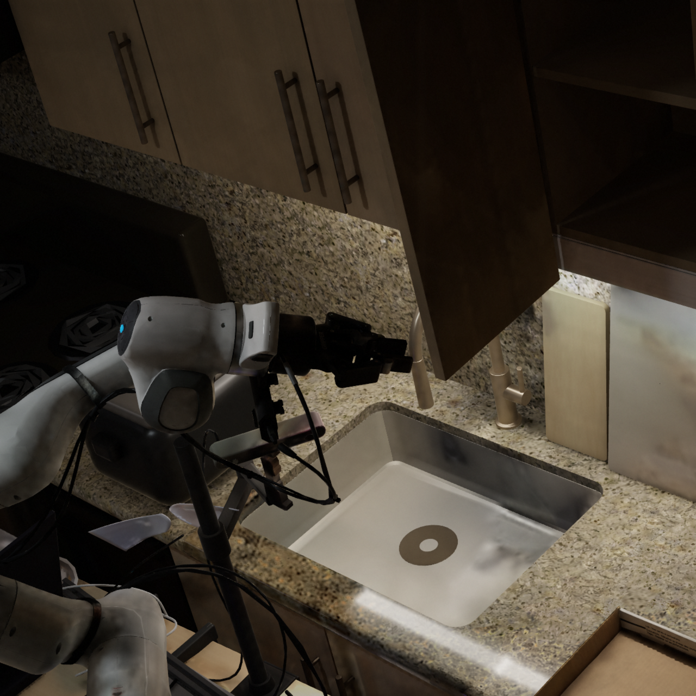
What is the distance between the camera and the dark brown wooden panel seen at x=453, y=61? Answer: 2.16 metres
how far away is the dark brown wooden panel seen at x=453, y=61 from the spot at x=659, y=13 Answer: 0.36 metres
If you measured straight from the spot at x=477, y=500 to the spot at x=535, y=685 with a ruler, what would you get? Answer: 0.65 metres
